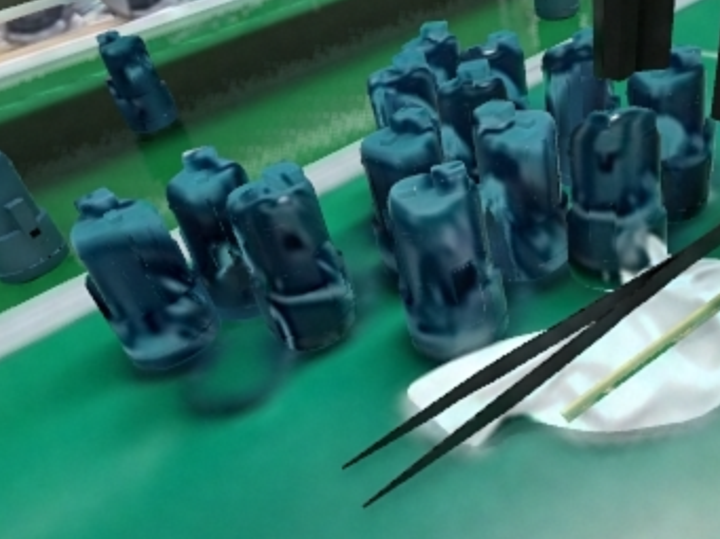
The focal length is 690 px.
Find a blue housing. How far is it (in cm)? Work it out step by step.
Location: (617, 235)
Opposite edges: (570, 198), (662, 198)
Size in pixels = 662 − 570 = 92 px
True size ≈ 3.9 cm
Depth = focal length × true size / size in pixels = 690 × 3.9 / 92 = 29.2 cm
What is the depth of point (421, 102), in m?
0.377
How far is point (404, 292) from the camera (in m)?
0.286
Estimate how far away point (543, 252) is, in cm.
32.1
